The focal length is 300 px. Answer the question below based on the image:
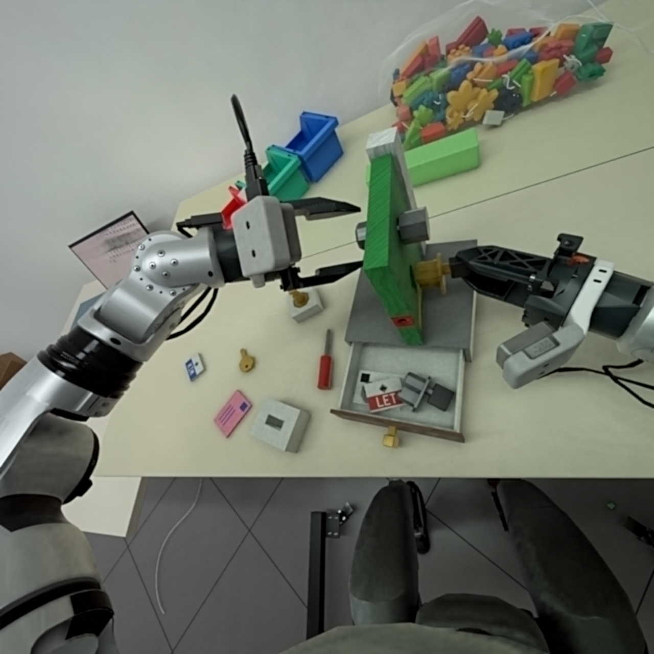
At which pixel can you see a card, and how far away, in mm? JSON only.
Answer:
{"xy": [227, 426], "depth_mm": 491}

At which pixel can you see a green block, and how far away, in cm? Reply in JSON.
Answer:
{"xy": [454, 155], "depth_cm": 48.6}

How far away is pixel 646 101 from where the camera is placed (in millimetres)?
426

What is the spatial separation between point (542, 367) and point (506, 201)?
0.329 m

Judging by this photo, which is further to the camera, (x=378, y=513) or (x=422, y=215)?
(x=378, y=513)

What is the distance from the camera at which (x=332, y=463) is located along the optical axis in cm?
39.8

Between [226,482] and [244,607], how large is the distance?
426mm

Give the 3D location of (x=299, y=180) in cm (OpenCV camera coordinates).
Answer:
(-5.9, -31.7, 65.3)

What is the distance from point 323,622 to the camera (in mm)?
888

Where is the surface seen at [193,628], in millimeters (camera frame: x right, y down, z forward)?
(-491, 1108, 1109)

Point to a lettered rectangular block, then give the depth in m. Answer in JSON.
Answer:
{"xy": [379, 401], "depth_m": 0.377}

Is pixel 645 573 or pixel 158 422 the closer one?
pixel 158 422

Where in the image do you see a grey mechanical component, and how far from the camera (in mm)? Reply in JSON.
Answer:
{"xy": [418, 385], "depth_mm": 358}

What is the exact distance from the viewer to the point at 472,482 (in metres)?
0.939

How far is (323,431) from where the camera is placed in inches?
16.61

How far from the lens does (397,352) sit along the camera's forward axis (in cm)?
41.6

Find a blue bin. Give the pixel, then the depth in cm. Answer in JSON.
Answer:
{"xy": [326, 149], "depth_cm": 64.7}

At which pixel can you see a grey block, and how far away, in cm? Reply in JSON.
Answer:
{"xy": [285, 430], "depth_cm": 40.9}

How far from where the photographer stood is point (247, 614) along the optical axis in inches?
41.38

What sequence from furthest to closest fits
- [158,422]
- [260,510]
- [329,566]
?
[260,510] → [329,566] → [158,422]

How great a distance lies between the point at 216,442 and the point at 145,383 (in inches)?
10.14

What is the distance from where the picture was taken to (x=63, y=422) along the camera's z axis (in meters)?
0.236

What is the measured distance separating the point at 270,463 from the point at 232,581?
1049mm
